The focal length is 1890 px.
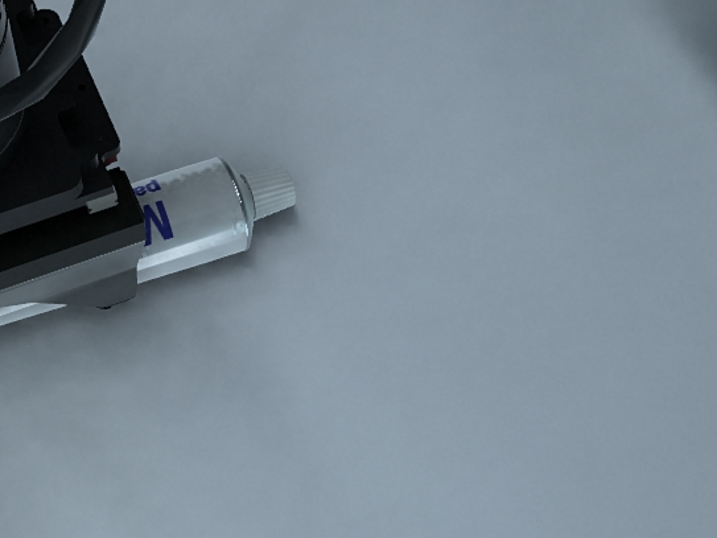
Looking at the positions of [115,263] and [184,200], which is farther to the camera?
[184,200]

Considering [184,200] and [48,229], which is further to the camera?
[184,200]

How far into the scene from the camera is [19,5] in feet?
1.883

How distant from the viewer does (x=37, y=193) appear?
21.24 inches

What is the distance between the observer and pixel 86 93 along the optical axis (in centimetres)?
56.5

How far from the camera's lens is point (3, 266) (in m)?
0.553

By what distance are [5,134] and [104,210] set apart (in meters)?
0.045

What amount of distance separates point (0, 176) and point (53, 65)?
0.133m

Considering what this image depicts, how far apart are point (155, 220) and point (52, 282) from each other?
60 mm

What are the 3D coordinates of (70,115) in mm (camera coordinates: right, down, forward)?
(-85, -45, 558)

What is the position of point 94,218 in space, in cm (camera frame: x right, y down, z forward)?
(-7.9, -1.5, 56.2)

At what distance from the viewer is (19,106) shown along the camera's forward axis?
1.390 ft

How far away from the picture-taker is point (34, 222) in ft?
1.840

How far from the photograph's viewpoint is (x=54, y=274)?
569 mm

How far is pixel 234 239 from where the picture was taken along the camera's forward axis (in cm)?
64.2

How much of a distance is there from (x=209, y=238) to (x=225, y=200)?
0.014m
